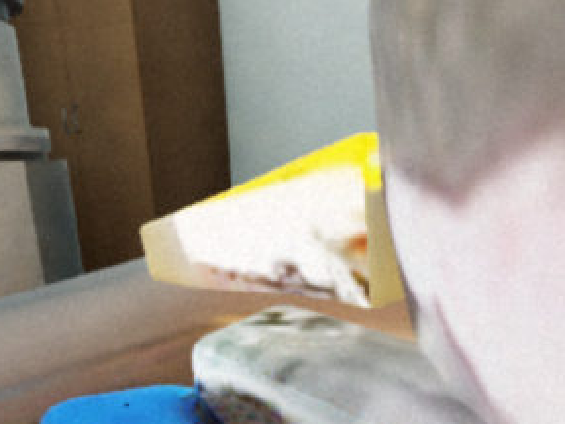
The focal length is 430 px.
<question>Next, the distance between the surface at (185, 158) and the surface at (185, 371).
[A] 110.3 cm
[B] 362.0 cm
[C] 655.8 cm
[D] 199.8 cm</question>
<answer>D</answer>
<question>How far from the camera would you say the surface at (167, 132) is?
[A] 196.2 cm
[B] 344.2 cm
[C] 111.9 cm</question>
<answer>A</answer>
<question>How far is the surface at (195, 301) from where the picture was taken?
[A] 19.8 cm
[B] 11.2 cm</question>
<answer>A</answer>
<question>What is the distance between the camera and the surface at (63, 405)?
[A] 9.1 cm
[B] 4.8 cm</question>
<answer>A</answer>
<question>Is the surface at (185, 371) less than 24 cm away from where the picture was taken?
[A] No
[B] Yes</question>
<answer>B</answer>
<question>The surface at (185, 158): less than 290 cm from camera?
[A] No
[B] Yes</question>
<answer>B</answer>
